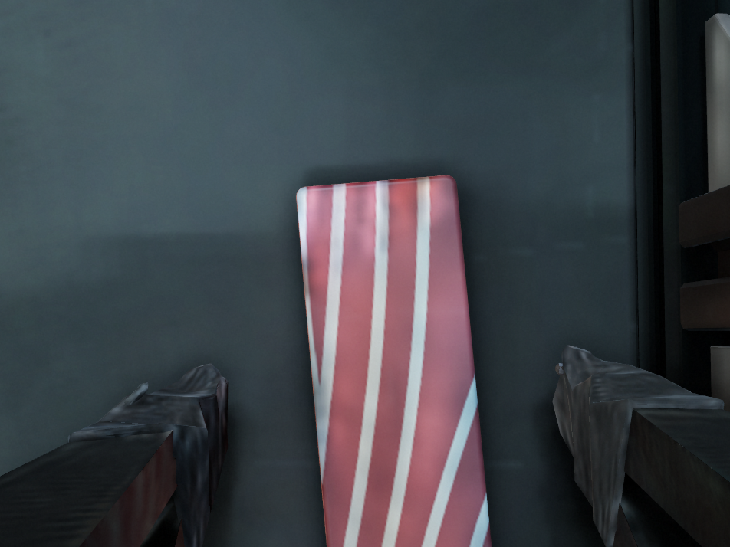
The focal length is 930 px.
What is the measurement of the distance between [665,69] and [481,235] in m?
0.040

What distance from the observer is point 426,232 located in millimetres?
149

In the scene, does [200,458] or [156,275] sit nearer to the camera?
[200,458]

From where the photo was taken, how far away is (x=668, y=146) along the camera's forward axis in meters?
0.148

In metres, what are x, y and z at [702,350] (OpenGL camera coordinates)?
(0.052, -0.012, -0.143)

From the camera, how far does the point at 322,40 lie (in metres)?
0.162

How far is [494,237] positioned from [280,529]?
0.061 metres

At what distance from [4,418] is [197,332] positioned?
0.113 ft

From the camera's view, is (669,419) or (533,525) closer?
(669,419)

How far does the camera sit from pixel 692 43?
14.6 centimetres

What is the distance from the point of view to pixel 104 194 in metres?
0.158

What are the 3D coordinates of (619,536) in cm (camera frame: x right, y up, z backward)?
(3.5, -3.6, -12.6)

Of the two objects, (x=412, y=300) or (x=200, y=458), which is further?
(x=412, y=300)

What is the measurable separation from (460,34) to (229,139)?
4.4 cm

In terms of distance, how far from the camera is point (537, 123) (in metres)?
0.163

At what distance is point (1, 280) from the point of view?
6.16 inches

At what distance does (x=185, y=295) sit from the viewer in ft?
0.518

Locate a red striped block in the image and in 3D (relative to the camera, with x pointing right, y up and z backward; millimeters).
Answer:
[411, 330], at (7, -9, -148)
